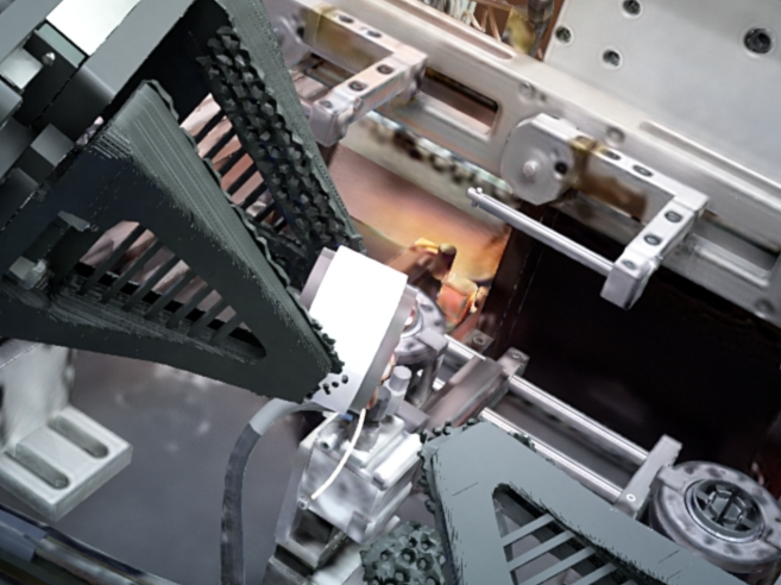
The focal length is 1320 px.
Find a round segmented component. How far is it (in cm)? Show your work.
Position in the image: (709, 495)
Opposite edges: (690, 487), (760, 533)
Span in the image = √((760 − 690)² + (533 − 487)²) = 84 px
Actual span ≈ 3.6 cm
Distance = focal length × actual span / span in the image = 1320 × 3.6 / 84 = 56.6 cm
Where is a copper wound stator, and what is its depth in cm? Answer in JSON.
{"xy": [335, 283], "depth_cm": 29.3}
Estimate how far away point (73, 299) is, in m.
0.29
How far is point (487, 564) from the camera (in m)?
0.25
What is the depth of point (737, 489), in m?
0.59
